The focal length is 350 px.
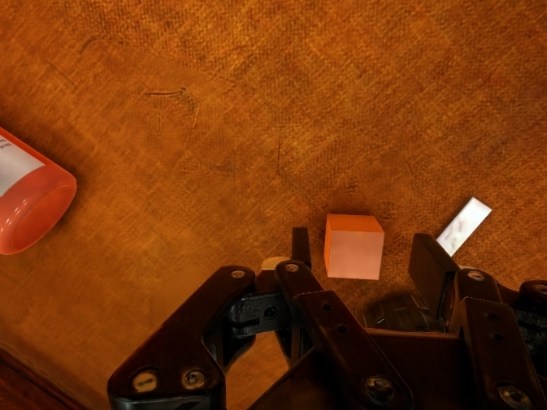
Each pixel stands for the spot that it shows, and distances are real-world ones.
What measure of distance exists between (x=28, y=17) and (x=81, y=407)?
0.863ft

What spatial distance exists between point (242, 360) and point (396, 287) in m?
0.108

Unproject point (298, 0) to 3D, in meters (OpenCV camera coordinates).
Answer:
(0.012, -0.095, 0.164)

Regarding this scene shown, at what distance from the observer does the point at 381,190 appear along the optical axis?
0.189m

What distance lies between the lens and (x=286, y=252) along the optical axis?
20.2 cm

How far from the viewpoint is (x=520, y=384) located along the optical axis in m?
0.070

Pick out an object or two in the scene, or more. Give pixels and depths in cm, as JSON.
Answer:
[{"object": "small orange cube", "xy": [363, 258], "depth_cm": 17.2}]

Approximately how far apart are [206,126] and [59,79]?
0.255ft

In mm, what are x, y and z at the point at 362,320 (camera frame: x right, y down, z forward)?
(52, 68, 207)

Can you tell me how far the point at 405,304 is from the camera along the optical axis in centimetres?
19.3

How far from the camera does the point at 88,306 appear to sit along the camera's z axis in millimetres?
225

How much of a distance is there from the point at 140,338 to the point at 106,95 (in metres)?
0.151

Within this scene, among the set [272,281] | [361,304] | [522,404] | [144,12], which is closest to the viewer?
[522,404]

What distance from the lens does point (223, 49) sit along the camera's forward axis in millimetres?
172

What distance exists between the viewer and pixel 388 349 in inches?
3.46

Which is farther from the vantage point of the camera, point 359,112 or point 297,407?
point 359,112

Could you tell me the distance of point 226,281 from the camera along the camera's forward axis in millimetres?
112

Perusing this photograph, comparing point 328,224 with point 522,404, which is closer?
point 522,404
